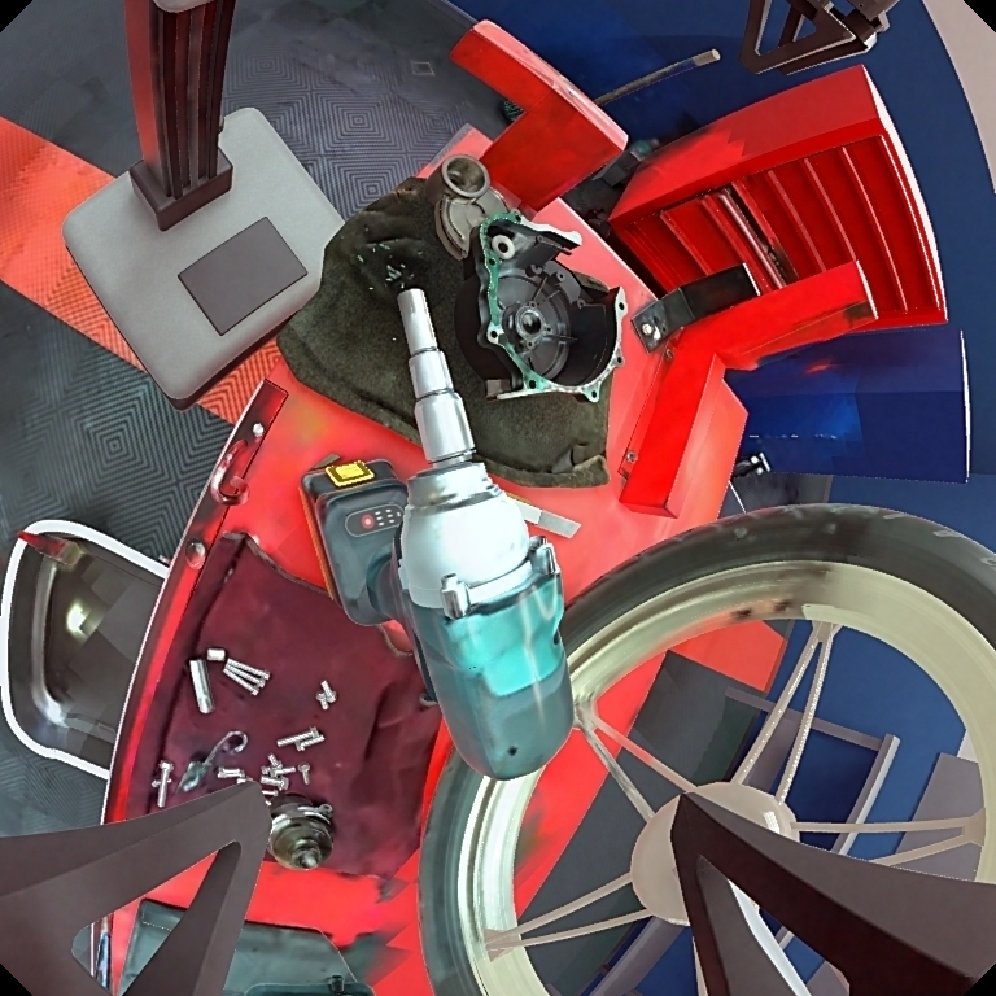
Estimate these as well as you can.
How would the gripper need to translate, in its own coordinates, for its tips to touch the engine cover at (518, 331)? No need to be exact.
right 3cm, up 19cm, forward 36cm
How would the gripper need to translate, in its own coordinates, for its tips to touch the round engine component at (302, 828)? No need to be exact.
left 16cm, down 23cm, forward 20cm
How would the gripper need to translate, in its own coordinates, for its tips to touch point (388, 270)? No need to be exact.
left 9cm, up 23cm, forward 32cm
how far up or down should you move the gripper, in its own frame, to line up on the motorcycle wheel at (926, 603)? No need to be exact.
down 2cm
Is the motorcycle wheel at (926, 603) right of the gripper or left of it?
right
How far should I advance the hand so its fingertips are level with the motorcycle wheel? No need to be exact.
14cm
